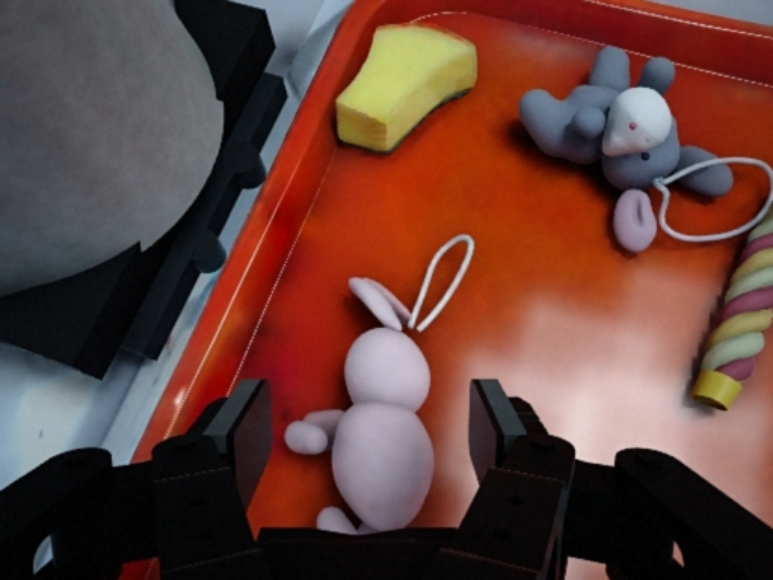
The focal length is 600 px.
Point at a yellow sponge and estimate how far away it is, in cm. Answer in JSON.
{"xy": [423, 70], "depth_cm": 25.8}
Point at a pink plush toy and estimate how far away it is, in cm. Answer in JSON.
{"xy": [393, 366], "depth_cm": 20.5}
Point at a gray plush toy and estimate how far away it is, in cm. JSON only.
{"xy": [640, 133], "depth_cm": 22.7}
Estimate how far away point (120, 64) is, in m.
0.19
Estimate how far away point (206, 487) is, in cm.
9.4
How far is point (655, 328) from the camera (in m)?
0.24
